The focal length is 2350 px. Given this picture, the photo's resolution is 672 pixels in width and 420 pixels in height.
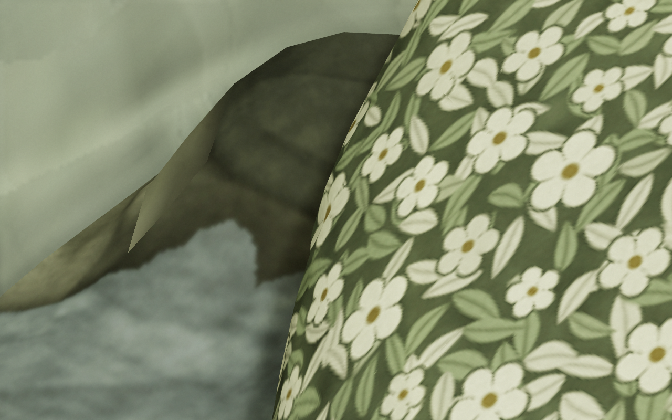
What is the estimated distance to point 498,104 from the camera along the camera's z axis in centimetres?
39.5

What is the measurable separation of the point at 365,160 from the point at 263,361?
0.280 feet

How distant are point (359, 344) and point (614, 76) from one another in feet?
0.198

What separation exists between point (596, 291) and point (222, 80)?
0.713 ft

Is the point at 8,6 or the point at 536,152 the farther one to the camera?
the point at 8,6

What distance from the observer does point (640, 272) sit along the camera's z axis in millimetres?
353

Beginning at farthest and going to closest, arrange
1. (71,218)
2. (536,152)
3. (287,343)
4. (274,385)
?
1. (71,218)
2. (274,385)
3. (287,343)
4. (536,152)

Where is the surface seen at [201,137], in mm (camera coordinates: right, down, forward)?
(-30, -16, 520)

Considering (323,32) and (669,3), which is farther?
(323,32)

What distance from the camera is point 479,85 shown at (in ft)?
1.320

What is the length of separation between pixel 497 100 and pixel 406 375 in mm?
54

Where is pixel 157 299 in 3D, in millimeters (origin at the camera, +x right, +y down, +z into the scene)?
(-38, 19, 501)

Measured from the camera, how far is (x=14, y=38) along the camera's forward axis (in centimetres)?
49.8

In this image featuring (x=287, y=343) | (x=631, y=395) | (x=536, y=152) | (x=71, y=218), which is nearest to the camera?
(x=631, y=395)

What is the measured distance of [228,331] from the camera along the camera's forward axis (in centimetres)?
49.6

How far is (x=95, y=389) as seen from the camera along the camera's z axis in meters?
0.492

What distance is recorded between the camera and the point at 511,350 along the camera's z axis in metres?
0.358

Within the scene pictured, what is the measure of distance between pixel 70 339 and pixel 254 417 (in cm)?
4.8

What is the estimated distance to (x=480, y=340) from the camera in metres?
0.364

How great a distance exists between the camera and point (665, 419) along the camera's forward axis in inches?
13.13

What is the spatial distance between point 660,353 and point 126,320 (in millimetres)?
183

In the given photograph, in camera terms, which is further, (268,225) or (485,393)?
(268,225)

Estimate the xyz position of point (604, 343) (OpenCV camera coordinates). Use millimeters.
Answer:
(40, 20, 349)
